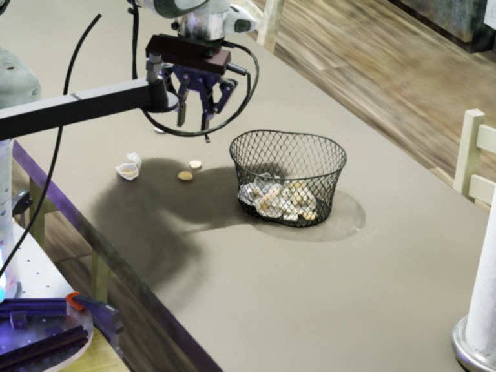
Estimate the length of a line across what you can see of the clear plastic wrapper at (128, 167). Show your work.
Physical size ≈ 4.4 cm
Edges: (122, 176), (138, 156)
Size in pixels = √((138 - 122)² + (176 - 156)²) = 26 px
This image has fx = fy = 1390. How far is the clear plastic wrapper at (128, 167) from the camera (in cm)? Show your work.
Depth = focal length × physical size / size in pixels = 1390 × 4.4 / 26 = 235.2 cm
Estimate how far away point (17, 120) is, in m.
1.364
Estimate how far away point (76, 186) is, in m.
2.360
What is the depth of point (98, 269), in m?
3.310
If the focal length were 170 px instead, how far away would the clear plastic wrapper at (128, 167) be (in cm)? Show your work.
Depth = focal length × physical size / size in pixels = 170 × 4.4 / 26 = 28.8 cm
